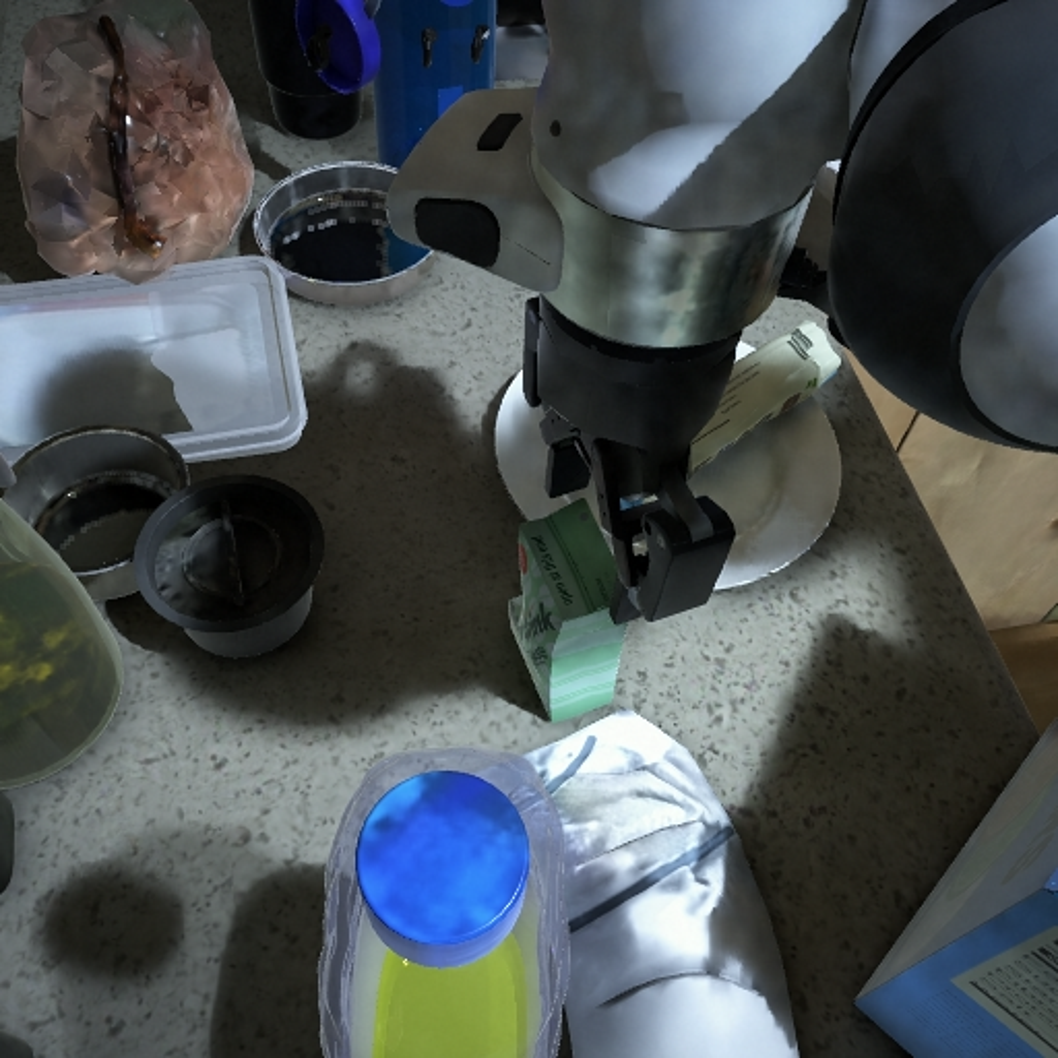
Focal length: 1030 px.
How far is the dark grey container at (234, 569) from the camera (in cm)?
55.5
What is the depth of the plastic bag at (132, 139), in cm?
70.6
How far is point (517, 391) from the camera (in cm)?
67.9
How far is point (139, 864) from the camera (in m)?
0.510
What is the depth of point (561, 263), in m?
0.315
